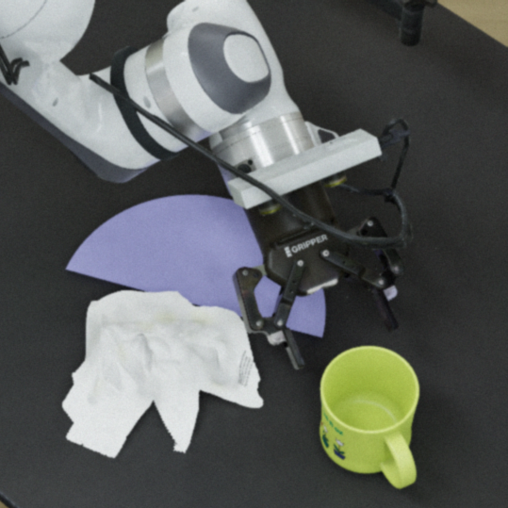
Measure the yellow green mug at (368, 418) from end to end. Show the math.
True size ~ 12.1 cm
Opposite edges: (366, 473), (371, 346)
Apparent size = sqrt((371 - 366)**2 + (473 - 346)**2) = 127 px
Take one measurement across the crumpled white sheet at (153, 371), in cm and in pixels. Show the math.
True size ~ 17.4 cm
Opposite edges: (72, 377), (255, 364)
Apparent size = sqrt((255 - 72)**2 + (377 - 364)**2) = 183 px
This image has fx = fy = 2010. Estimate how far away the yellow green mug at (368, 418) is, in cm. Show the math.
Distance = focal length * true size / apparent size = 2010 * 12.1 / 127 = 191.5 cm
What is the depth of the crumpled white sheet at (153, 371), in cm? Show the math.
Distance = focal length * true size / apparent size = 2010 * 17.4 / 183 = 191.1 cm
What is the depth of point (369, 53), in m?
2.059
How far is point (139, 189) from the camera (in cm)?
201.5
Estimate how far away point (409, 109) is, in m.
2.023
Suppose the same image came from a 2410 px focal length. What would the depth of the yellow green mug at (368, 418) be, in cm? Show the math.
Distance = focal length * true size / apparent size = 2410 * 12.1 / 127 = 229.6 cm
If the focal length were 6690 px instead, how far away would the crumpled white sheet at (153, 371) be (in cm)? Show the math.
Distance = focal length * true size / apparent size = 6690 * 17.4 / 183 = 636.1 cm
